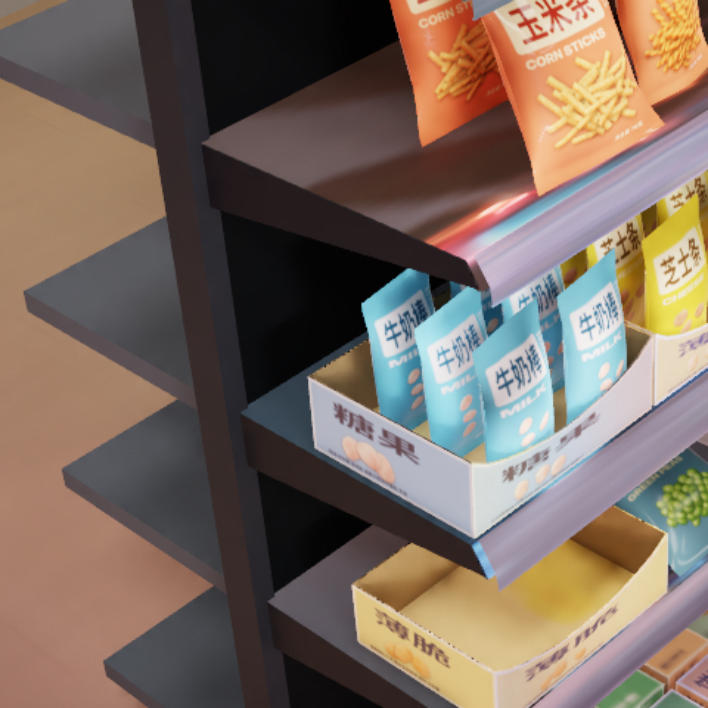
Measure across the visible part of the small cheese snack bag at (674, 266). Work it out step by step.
Real size ≈ 13.1 cm
Endpoints: (673, 214), (677, 334)
Size in the image = √((677 - 673)² + (334 - 214)²) = 120 px
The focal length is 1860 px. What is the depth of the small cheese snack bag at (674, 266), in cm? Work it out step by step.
Distance from the camera = focal length · real size / size in the image = 1860 · 13.1 / 120 = 203.1 cm
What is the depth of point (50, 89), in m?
2.033
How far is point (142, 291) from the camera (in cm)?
228.6
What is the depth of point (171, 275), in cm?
231.1
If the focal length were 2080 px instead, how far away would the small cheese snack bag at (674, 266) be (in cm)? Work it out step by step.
Distance from the camera = focal length · real size / size in the image = 2080 · 13.1 / 120 = 227.1 cm
